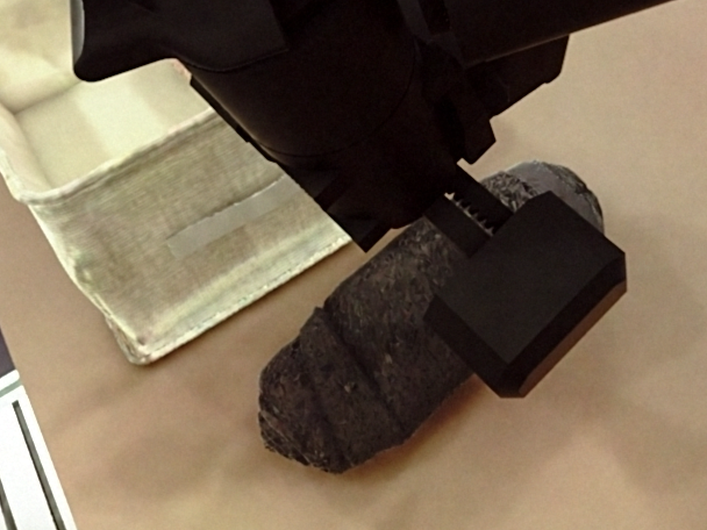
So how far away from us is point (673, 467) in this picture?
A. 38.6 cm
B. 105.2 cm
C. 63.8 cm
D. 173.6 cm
A
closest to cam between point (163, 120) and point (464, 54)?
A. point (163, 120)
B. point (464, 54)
B
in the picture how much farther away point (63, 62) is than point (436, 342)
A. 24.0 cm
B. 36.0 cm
A
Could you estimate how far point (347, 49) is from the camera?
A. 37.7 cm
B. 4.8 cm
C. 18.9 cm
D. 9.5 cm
C
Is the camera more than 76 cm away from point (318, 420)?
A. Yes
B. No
B
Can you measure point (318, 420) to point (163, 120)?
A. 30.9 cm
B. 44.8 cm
A
